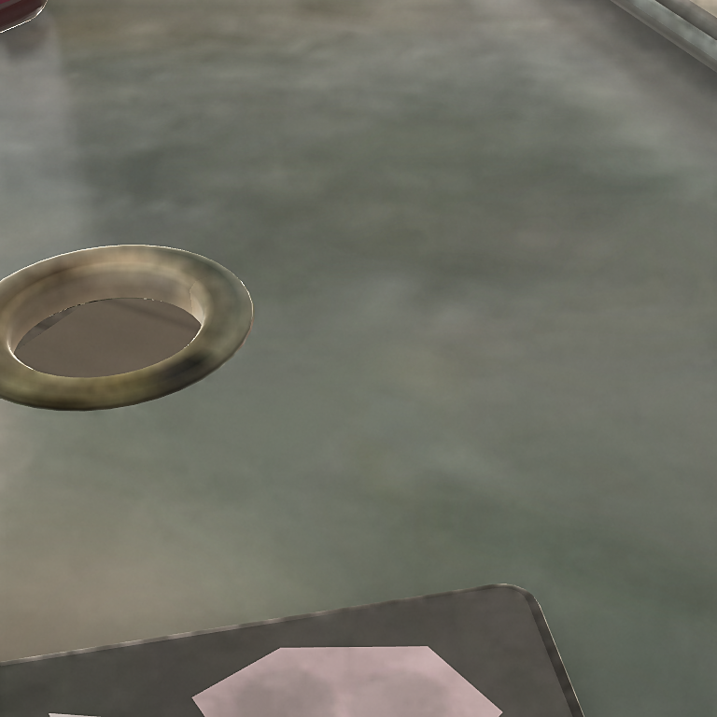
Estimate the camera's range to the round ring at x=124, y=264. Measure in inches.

The range from the camera to the round ring at x=124, y=264 is 18.8 in.

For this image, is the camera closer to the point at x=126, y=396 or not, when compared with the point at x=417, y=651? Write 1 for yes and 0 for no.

0

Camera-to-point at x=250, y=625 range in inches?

In this image, the depth of the point at x=250, y=625 is roughly 12.6 in.

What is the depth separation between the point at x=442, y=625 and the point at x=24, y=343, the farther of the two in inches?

Taking the point at x=442, y=625 as the reference, the point at x=24, y=343 is farther away by 59.2 in.

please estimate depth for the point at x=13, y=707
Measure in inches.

In camera coordinates, the point at x=13, y=707 has a depth of 12.0 in.

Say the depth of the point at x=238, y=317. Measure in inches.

The camera sees the point at x=238, y=317 at a depth of 17.8 in.

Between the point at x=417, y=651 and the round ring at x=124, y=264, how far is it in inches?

The actual distance between the round ring at x=124, y=264 and the point at x=417, y=651 is close to 7.8 in.

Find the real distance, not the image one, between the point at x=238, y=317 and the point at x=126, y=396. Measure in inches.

The estimated distance from the point at x=126, y=396 to the point at x=238, y=317 is 1.6 in.

